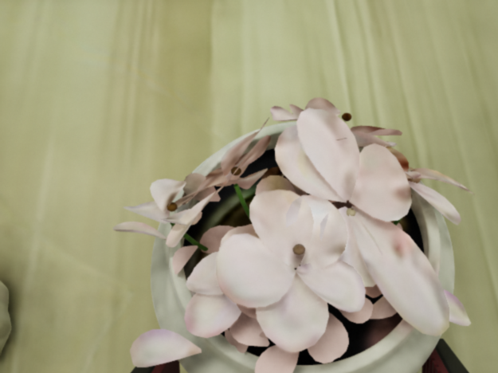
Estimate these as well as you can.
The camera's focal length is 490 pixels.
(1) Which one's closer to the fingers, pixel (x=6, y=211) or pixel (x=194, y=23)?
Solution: Pixel (x=6, y=211).
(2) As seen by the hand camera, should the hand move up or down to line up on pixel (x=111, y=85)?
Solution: Up.
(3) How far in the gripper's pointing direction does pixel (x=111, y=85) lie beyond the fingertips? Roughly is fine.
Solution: 12cm.
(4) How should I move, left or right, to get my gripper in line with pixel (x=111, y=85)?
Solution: Left.
